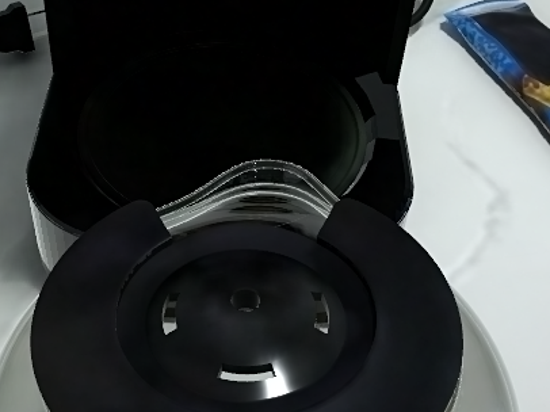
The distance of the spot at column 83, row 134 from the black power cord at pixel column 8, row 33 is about 11.7 cm.
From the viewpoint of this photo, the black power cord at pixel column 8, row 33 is 41.7 cm away.
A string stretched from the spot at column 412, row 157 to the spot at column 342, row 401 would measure 23.6 cm.
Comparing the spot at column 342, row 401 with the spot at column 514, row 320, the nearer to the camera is the spot at column 342, row 401.
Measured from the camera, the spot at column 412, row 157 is 39.8 cm away.
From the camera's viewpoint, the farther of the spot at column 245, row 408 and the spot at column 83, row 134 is the spot at column 83, row 134.
